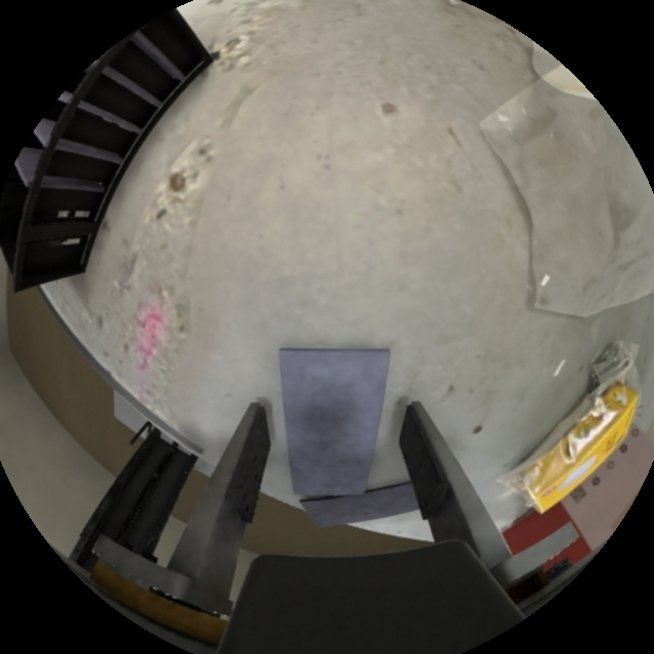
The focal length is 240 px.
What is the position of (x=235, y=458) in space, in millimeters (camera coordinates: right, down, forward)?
(-29, 42, 66)

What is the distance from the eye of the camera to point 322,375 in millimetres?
103

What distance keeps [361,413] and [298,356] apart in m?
0.041

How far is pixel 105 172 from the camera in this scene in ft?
0.212

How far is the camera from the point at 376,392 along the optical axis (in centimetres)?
10.6

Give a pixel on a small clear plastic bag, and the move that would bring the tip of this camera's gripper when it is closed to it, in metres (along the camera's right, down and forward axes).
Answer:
(594, 382), offset (0.217, 0.002, 0.009)

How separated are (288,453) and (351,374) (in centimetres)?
5.9

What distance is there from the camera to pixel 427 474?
0.067 m

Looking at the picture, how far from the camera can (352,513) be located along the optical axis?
14.2cm

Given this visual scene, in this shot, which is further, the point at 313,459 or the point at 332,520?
the point at 332,520

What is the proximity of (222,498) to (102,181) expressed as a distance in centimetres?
14.4

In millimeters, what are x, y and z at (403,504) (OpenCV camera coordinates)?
(56, 130, 140)

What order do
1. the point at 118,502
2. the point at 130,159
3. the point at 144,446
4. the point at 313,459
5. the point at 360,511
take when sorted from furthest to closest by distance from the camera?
the point at 144,446 > the point at 118,502 > the point at 360,511 > the point at 313,459 > the point at 130,159

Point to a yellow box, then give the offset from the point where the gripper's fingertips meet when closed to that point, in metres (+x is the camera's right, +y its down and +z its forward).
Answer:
(559, 458), offset (0.196, 0.069, 0.018)

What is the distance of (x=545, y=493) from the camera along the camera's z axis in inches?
4.52

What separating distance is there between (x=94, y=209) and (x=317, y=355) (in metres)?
0.139

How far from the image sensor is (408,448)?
0.291ft

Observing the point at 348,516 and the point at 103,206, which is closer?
the point at 103,206

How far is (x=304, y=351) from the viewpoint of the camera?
9.9cm
